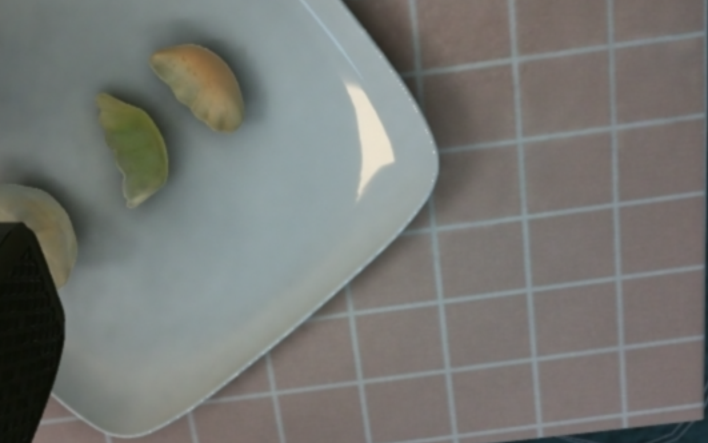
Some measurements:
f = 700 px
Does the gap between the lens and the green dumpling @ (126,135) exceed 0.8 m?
no

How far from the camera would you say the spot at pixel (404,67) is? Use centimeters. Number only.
34.4

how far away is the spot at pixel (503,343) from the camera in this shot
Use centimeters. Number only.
37.8

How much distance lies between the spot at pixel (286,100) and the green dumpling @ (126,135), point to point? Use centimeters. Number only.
7.6

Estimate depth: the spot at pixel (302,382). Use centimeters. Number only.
37.9

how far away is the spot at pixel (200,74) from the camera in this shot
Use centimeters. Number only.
31.5

